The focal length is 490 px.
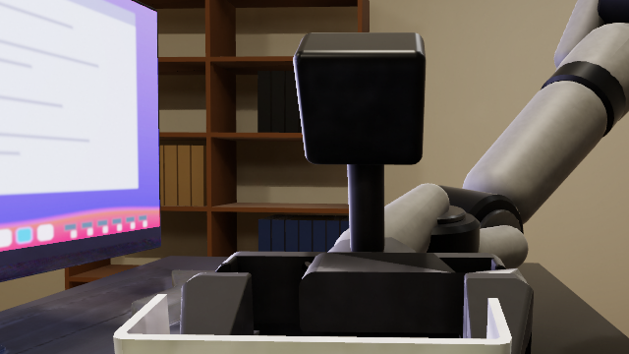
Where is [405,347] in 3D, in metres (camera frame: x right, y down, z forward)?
(0.013, 0.024, 0.067)

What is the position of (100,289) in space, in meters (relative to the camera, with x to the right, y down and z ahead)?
(-0.329, 0.178, 0.830)

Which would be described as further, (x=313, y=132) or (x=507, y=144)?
(x=507, y=144)

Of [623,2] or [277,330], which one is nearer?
[277,330]

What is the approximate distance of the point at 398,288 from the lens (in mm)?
151

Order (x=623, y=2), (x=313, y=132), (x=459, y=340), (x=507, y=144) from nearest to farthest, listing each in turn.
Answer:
1. (x=459, y=340)
2. (x=313, y=132)
3. (x=507, y=144)
4. (x=623, y=2)

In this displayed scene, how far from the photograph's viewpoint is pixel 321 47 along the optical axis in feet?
0.519

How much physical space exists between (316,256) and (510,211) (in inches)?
6.99

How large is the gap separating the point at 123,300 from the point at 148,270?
217 mm

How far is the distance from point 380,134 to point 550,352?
17.21 inches

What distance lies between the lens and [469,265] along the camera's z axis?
0.551 ft

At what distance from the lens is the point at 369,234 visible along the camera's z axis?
189 mm

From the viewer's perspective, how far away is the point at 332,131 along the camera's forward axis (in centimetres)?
16.8

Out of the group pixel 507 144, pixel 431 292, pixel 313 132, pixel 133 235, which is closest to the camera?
pixel 431 292

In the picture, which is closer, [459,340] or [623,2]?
[459,340]

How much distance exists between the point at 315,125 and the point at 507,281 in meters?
0.079

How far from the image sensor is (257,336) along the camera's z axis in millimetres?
72

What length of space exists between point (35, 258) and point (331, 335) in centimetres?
46.9

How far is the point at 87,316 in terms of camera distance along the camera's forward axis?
0.682 m

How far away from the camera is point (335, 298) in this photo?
0.509 feet

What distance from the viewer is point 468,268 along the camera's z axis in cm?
16.8

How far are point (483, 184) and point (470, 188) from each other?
11 mm

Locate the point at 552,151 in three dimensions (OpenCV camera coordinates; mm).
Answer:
(164, -18, 322)
